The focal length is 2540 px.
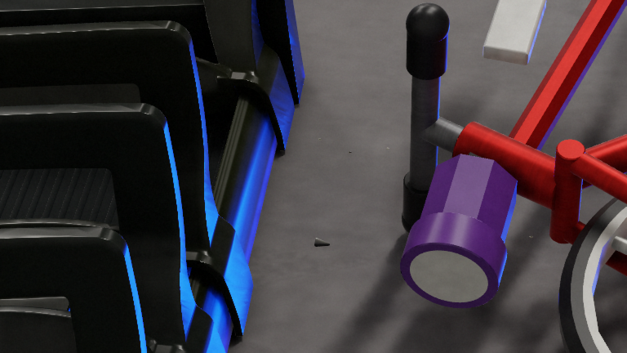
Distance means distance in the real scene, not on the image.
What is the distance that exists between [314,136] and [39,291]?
6.90 inches

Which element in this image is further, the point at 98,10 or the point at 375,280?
the point at 98,10

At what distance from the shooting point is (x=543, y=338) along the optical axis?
0.62 metres

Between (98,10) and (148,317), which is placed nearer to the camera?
(148,317)

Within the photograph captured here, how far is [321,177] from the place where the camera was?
690mm

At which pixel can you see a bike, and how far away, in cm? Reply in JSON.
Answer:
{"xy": [554, 179], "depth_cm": 61.3}

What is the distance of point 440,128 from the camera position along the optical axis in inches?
24.77

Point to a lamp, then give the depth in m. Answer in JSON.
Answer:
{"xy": [450, 239], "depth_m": 0.593}

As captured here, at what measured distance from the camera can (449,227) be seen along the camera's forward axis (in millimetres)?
595

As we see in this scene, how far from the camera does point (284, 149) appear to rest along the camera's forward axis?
0.70 meters

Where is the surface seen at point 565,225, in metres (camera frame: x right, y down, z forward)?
(0.062, 0.012, 0.621)

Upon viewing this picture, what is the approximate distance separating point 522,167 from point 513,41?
4.8 centimetres

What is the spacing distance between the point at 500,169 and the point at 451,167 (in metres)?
0.01

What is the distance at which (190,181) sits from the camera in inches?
24.70

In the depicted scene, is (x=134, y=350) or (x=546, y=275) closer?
(x=134, y=350)

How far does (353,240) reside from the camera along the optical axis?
0.66m

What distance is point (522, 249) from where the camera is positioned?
652 mm

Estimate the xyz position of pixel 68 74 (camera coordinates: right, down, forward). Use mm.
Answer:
(-60, -25, 621)

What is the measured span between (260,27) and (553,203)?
0.425 ft
